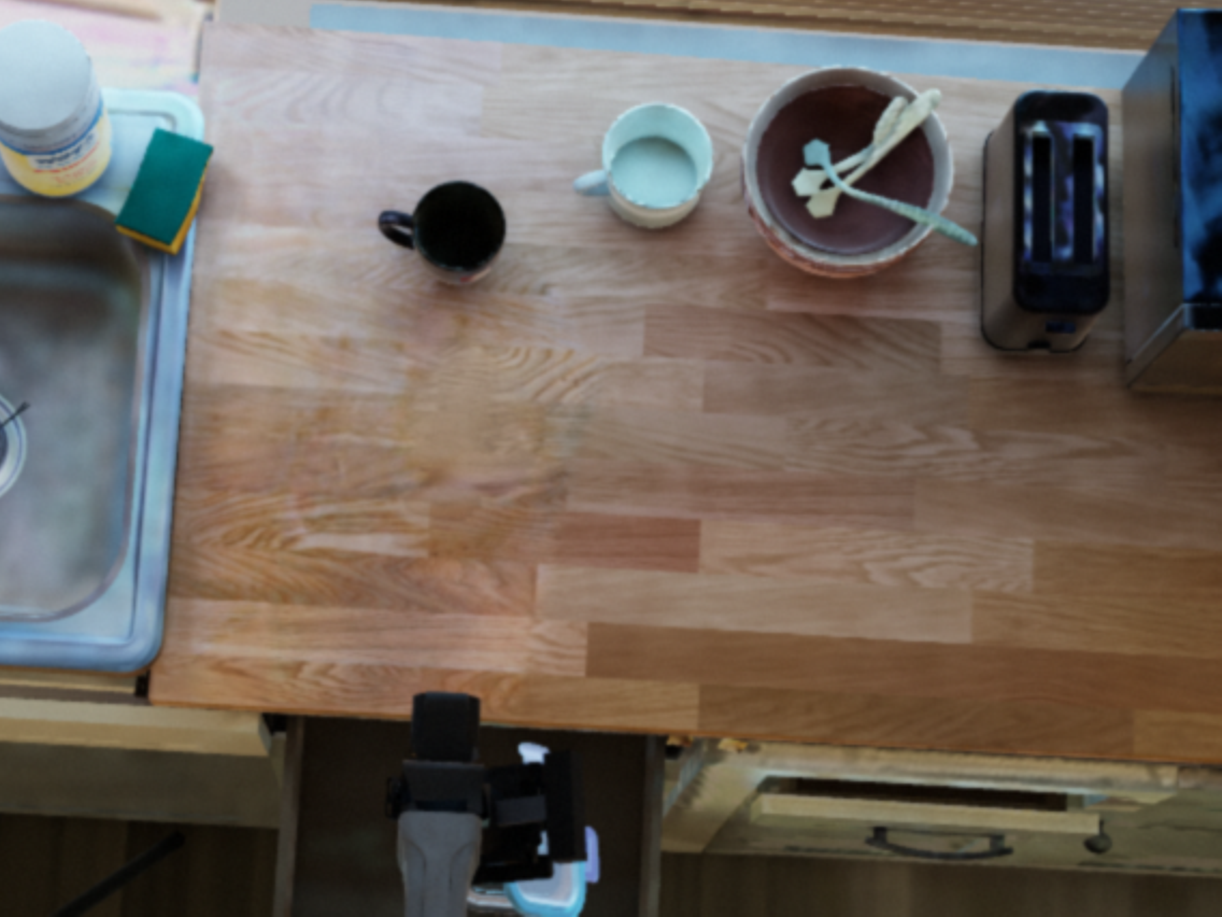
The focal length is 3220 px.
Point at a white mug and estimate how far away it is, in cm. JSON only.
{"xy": [655, 173], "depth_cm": 301.7}
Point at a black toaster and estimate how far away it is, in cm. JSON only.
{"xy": [1061, 295], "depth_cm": 285.1}
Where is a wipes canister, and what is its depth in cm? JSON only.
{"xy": [57, 89], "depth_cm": 278.8}
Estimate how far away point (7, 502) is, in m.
3.124
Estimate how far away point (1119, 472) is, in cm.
297.3
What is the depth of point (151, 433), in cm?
294.1
